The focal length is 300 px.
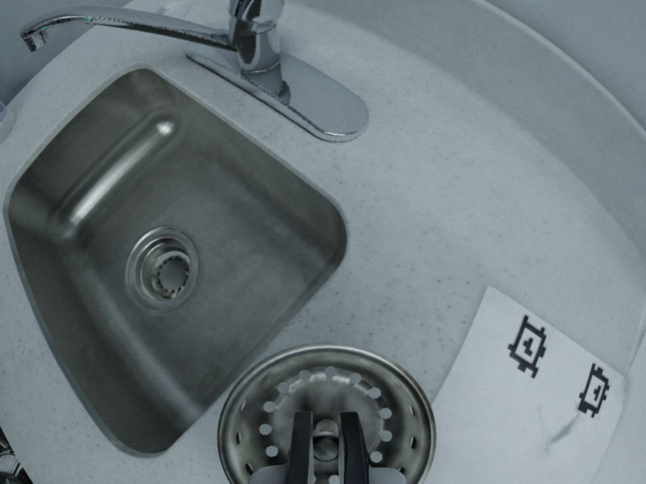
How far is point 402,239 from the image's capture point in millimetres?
213

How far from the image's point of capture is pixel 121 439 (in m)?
0.175

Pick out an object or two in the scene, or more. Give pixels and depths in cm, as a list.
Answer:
- faucet base plate (306,83): 24.2 cm

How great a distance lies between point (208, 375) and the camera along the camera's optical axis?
0.312 meters

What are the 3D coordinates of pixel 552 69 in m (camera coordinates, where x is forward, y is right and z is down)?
(0.179, 0.203, -0.153)

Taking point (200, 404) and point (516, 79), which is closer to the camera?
point (516, 79)

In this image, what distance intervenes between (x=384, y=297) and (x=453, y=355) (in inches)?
2.57

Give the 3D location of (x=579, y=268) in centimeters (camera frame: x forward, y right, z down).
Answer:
(20.7, 23.8, 2.4)

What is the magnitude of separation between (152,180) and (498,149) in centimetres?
45.1

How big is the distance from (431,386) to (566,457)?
0.537 feet

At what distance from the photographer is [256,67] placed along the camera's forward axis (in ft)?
0.782

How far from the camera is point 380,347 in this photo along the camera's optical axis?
187 mm

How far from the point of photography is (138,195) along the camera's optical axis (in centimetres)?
39.0

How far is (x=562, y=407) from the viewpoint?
0.542ft

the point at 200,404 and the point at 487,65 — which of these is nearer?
the point at 487,65

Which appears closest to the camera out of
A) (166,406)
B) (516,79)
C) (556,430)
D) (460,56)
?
(556,430)

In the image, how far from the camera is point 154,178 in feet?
1.310

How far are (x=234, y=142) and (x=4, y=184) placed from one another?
0.333 m
